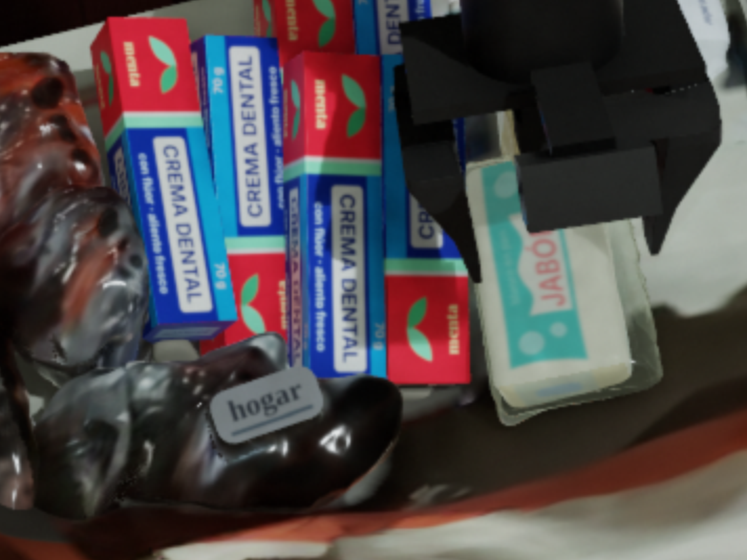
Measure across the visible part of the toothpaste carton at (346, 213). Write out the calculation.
Physical size: about 4.3 cm
Edge pixels: (283, 215), (381, 213)
Size in the image = sqrt((381 - 283)^2 + (215 - 213)^2) = 98 px
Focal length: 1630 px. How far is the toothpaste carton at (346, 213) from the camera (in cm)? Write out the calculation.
Distance = focal length * physical size / size in the image = 1630 * 4.3 / 98 = 71.5 cm
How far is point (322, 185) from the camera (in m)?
0.691
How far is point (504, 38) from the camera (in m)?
0.570
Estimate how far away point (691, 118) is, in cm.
57.9
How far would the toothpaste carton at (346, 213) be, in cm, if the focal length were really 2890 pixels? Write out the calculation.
Distance = focal length * physical size / size in the image = 2890 * 4.3 / 98 = 126.8 cm
